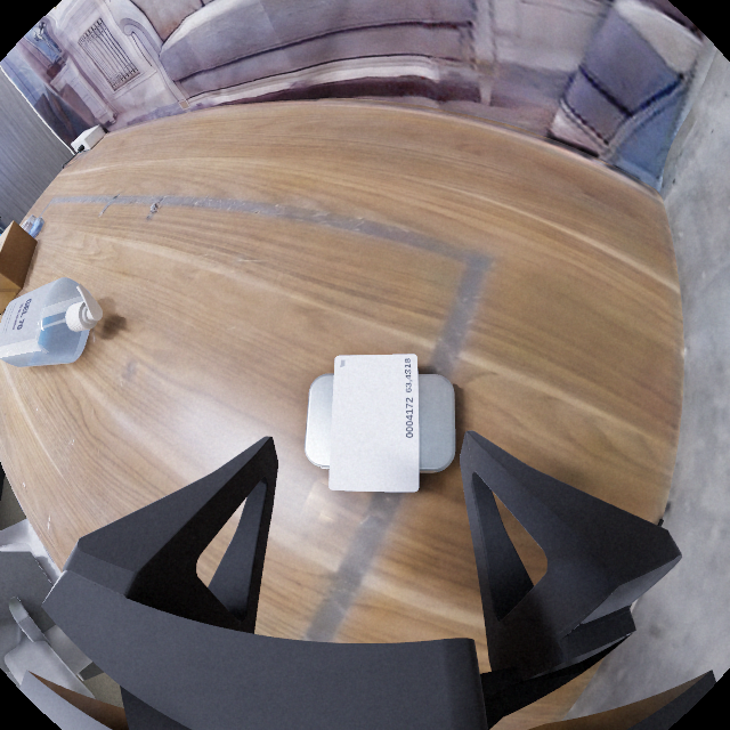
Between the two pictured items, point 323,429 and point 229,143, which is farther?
point 229,143

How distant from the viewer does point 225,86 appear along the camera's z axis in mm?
399

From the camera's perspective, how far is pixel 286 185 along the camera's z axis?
0.323 meters

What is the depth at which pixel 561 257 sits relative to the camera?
0.252m

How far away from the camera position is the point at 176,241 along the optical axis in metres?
0.319

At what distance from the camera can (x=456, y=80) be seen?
0.983 feet

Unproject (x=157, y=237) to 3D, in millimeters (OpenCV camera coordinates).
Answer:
(-257, -158, 328)

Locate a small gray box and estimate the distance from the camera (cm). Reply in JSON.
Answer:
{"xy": [430, 396], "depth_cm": 20.2}

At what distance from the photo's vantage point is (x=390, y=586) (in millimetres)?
183

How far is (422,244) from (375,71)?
327 millimetres

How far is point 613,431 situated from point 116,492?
425 mm

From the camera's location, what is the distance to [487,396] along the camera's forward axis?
220 millimetres

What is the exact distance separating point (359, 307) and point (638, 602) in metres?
0.348

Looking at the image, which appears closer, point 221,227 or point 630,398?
point 630,398

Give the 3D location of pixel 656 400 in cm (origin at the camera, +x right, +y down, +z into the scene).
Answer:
(24.5, 3.0, 19.7)

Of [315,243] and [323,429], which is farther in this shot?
[315,243]

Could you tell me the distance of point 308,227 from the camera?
0.964ft

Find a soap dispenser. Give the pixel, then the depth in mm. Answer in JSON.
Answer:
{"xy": [33, 326], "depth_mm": 221}

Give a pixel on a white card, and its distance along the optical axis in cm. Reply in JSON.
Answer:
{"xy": [390, 422], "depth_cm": 19.7}

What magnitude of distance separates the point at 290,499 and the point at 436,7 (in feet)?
1.723
